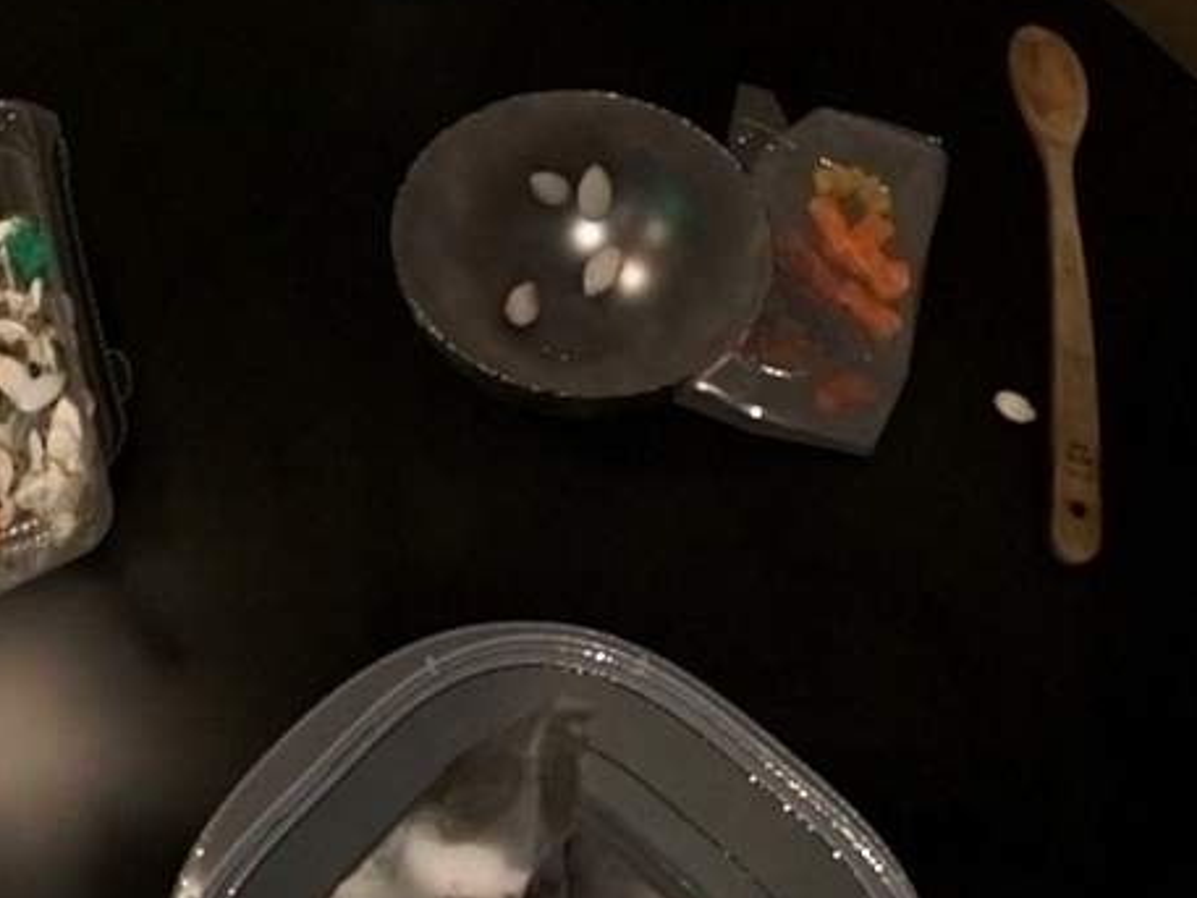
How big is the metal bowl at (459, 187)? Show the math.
Actual span ≈ 12.5 cm
Edges: (392, 255), (774, 255)
Span in pixels = 774 − 392 = 382 px
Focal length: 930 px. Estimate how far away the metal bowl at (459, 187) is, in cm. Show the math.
Depth = focal length × actual span ÷ span in pixels = 930 × 12.5 ÷ 382 = 30.4 cm
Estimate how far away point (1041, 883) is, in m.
0.27
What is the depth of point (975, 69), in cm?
41.4
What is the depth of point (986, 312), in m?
0.35
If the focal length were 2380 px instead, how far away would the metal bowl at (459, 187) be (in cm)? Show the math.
Depth = focal length × actual span ÷ span in pixels = 2380 × 12.5 ÷ 382 = 77.9 cm
